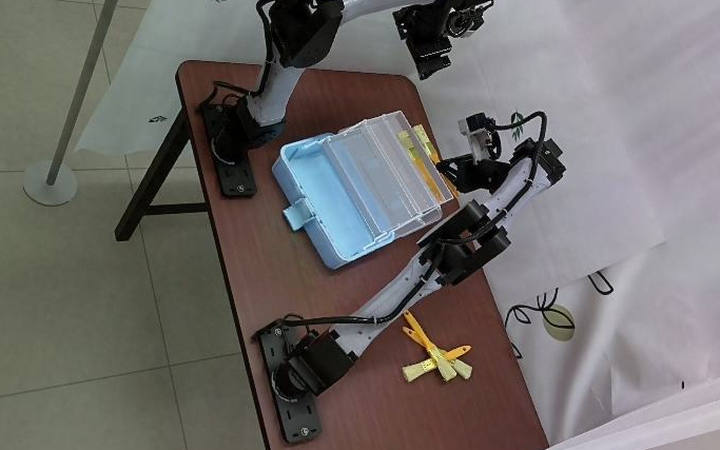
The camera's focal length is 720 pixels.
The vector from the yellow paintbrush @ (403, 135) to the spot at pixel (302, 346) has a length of 55 cm.
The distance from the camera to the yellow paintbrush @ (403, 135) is 150 cm.
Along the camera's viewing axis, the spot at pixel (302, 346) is 116 cm out.
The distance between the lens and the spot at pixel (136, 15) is 236 cm.
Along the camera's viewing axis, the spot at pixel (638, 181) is 126 cm out.
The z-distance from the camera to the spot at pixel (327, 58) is 157 cm.
